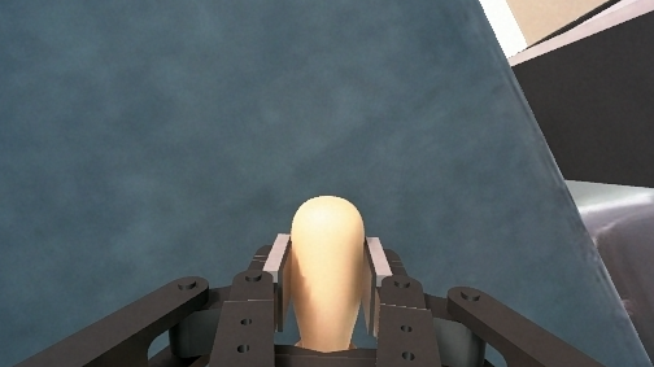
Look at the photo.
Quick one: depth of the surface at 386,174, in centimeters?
~21.6 cm

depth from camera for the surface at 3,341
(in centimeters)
~20.3 cm

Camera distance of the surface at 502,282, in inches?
~9.0 in

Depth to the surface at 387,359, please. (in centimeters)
~7.1 cm

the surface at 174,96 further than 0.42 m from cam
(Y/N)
N

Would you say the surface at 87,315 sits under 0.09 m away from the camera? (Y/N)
N

